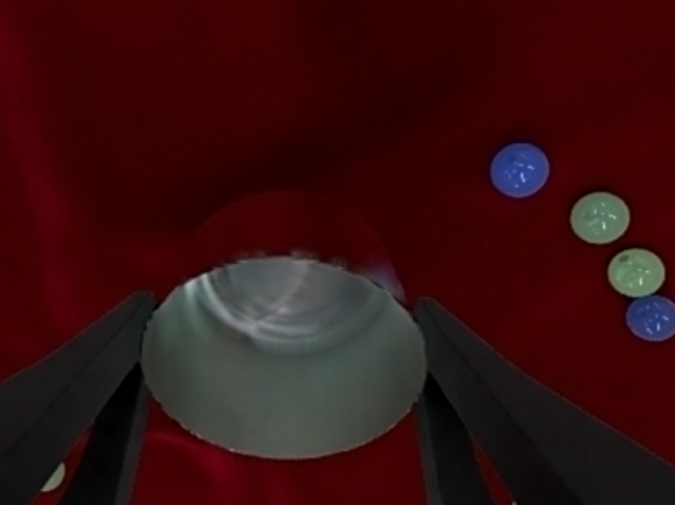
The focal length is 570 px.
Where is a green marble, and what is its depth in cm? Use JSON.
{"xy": [611, 214], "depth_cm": 14.5}
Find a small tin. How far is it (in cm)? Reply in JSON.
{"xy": [285, 348], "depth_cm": 14.0}
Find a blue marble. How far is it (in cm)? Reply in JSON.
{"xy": [646, 315], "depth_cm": 16.7}
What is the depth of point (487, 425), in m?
0.077
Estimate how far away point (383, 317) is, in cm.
12.6
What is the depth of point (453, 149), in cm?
14.9
